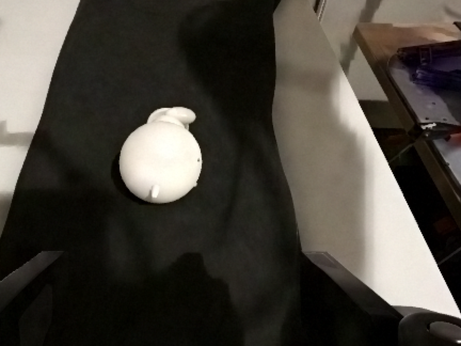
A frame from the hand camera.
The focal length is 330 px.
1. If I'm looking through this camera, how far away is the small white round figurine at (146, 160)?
approx. 16.9 centimetres
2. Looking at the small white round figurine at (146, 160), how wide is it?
approx. 4.4 centimetres
